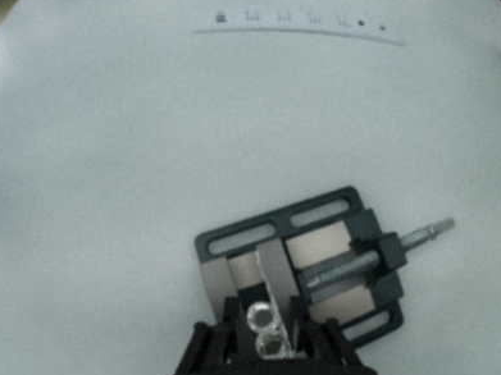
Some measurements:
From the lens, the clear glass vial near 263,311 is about 8.0 inches away.
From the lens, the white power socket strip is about 12.4 inches away.
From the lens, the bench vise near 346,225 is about 8.8 inches away.
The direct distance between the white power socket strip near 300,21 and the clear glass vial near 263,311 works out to 14.0 inches.
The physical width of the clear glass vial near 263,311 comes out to 0.8 inches.
